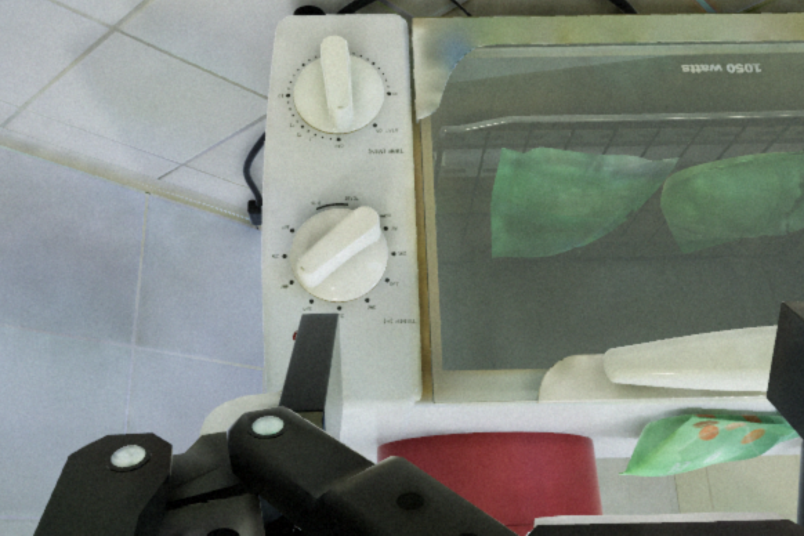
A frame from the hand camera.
Query: Which horizontal and vertical shift centers the end effector on the green packet near (659,449) (centimetres)?
Result: 8.5 centimeters right, then 12.8 centimeters down.
Query: Is the point at (4,177) less than 20 centimeters from where the fingers end?
Result: No.
Query: What's the remaining forward stroke to the green packet near (659,449) (centimetres)?
Result: Approx. 13.8 centimeters.
